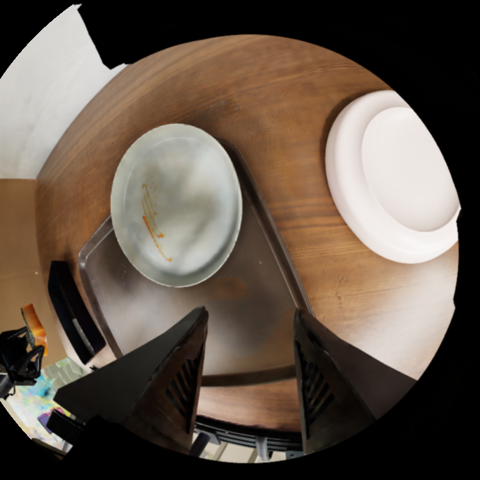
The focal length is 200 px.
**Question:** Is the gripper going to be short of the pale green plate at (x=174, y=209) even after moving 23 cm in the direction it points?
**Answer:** No

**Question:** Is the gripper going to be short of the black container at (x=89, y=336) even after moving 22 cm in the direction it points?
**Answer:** No

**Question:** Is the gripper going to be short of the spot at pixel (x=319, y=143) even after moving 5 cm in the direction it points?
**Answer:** Yes

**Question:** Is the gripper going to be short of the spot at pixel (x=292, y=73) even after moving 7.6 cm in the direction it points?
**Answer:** Yes

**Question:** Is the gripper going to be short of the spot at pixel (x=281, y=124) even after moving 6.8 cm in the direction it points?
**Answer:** Yes

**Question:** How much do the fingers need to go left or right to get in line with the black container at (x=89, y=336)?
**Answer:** For the black container at (x=89, y=336): 0.353 m left.

